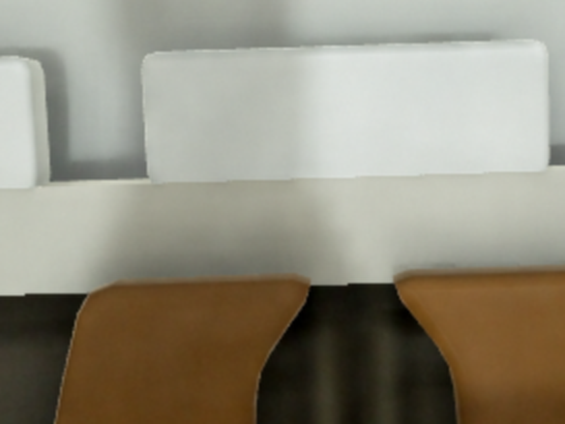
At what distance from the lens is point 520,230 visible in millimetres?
147

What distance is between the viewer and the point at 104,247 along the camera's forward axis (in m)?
0.150

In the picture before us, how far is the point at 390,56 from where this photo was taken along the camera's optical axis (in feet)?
0.478

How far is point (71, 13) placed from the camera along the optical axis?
17.6cm

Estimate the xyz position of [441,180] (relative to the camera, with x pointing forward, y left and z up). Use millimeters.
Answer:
(147, -22, 4)

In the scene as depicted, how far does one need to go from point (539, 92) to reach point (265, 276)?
4.5 centimetres

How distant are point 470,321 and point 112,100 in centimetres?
7.2

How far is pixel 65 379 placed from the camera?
145 millimetres

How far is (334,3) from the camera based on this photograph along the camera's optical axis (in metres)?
0.174

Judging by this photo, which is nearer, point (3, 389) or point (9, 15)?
point (3, 389)

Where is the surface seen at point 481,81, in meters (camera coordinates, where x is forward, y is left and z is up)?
(0.145, -0.027, 0.018)

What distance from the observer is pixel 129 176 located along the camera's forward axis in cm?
17.8

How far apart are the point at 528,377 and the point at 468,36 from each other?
6.0cm

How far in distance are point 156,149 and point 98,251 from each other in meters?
0.016

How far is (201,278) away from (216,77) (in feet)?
0.090

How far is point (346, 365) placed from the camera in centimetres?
15.3

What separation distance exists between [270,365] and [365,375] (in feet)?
0.045

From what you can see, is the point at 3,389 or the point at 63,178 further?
the point at 63,178

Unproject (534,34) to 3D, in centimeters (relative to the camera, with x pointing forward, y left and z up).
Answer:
(17.2, -4.1, 2.9)

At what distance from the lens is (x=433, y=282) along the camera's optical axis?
0.462ft
